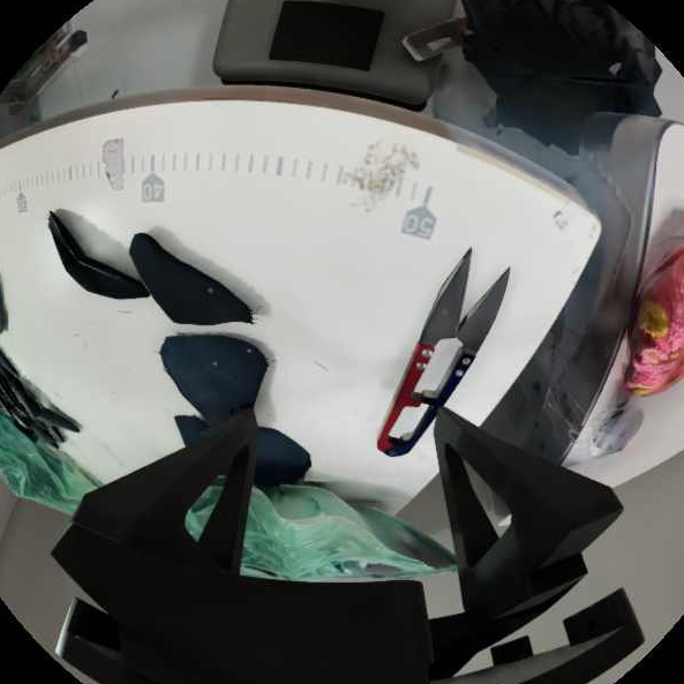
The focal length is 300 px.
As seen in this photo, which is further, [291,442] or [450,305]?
[291,442]

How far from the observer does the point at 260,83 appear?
0.474 m

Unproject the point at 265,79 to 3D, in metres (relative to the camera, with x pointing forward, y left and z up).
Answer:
(0.431, 0.162, 0.548)

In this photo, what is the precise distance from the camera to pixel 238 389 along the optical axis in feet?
0.460

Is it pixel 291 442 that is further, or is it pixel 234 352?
pixel 291 442

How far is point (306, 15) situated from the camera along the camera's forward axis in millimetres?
313

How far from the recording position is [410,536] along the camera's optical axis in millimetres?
195

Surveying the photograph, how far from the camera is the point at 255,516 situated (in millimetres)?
184

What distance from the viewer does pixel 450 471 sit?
9.6 centimetres

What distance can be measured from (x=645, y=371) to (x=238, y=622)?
23.7 centimetres

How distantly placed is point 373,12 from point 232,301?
650 millimetres

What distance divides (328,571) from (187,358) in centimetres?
18.3

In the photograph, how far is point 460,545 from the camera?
7.9 cm

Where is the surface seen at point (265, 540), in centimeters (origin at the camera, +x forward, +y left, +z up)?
(17.8, 5.7, -14.5)

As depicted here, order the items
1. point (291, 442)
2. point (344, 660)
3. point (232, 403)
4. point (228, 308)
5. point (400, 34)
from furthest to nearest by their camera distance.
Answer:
point (400, 34)
point (291, 442)
point (232, 403)
point (228, 308)
point (344, 660)

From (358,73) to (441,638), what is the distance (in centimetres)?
69.6

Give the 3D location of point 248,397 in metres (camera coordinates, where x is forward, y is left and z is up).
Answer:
(0.144, 0.048, -0.028)

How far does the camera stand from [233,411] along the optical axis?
0.480 ft

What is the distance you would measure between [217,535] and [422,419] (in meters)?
0.112

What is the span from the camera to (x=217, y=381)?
0.448 feet

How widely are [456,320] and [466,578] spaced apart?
99mm

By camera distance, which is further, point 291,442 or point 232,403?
point 291,442

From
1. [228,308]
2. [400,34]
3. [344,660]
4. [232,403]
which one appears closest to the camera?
[344,660]
